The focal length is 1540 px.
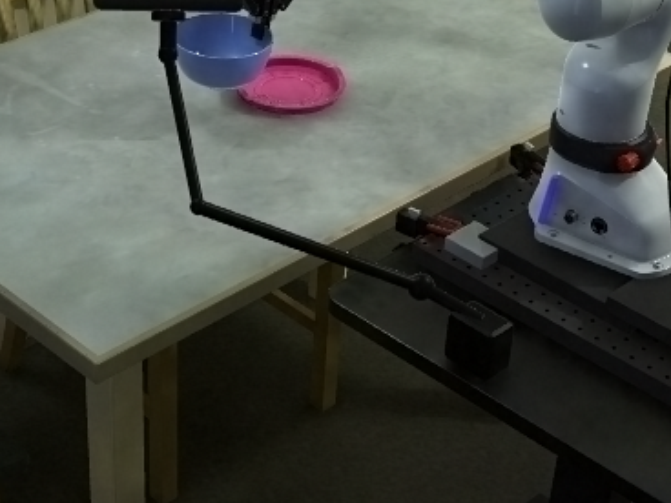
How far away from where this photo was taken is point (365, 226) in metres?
2.07

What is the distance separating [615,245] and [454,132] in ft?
1.39

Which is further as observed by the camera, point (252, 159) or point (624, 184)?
point (252, 159)

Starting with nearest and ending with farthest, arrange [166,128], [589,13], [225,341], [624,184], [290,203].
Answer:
[589,13]
[624,184]
[290,203]
[166,128]
[225,341]

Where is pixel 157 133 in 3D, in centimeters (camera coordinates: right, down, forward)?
(-26.0, -17.2, 224.0)

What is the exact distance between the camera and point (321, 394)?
2.89m

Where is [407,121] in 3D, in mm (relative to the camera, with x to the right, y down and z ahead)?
(107, -195, 2310)

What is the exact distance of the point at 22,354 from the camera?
9.843ft

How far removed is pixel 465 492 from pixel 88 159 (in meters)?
0.99

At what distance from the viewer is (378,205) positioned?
211.1 centimetres

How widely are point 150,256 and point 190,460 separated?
88.1 cm

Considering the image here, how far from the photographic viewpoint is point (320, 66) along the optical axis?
2418mm

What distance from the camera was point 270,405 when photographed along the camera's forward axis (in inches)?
114.86

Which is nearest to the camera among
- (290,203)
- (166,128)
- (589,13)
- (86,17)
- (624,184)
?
(589,13)

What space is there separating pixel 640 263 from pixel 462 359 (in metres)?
0.27

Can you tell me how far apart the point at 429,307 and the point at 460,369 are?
127mm

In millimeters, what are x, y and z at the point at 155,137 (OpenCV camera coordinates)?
(-262, -166, 2231)

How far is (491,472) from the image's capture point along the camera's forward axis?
9.183 feet

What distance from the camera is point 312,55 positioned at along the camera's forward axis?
2474mm

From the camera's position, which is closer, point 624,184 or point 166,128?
point 624,184

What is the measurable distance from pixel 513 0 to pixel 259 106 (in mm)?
602

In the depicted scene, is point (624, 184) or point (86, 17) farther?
point (86, 17)

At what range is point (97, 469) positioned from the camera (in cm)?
210.3
